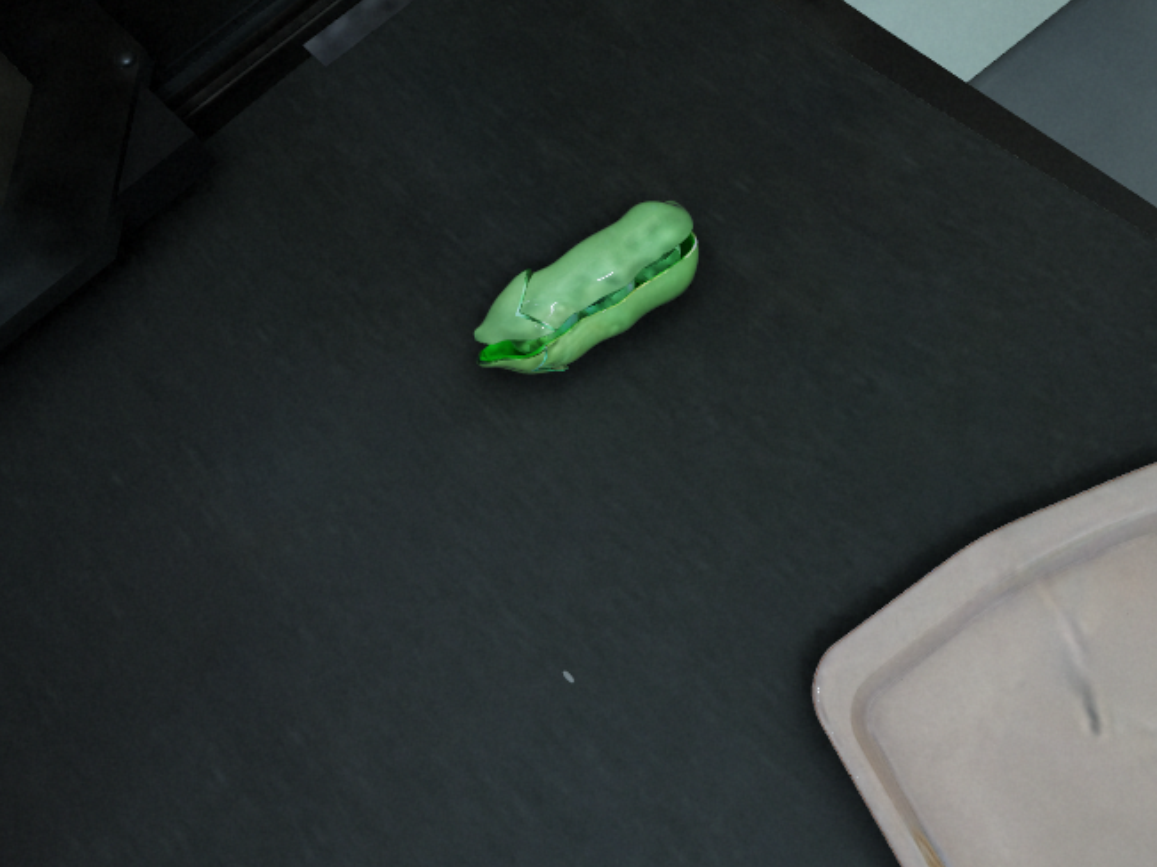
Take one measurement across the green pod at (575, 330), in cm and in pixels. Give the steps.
Actual size ≈ 7.6 cm
Endpoints: (506, 369), (698, 262)
Size in pixels = √((698 − 506)² + (369 − 262)²) = 220 px
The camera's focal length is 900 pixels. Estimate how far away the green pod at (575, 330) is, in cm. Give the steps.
Depth = focal length × actual size ÷ size in pixels = 900 × 7.6 ÷ 220 = 31.1 cm
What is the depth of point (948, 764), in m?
0.265
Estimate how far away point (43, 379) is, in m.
0.334
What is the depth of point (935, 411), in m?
0.304
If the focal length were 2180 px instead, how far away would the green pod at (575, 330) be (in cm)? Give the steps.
Depth = focal length × actual size ÷ size in pixels = 2180 × 7.6 ÷ 220 = 75.3 cm
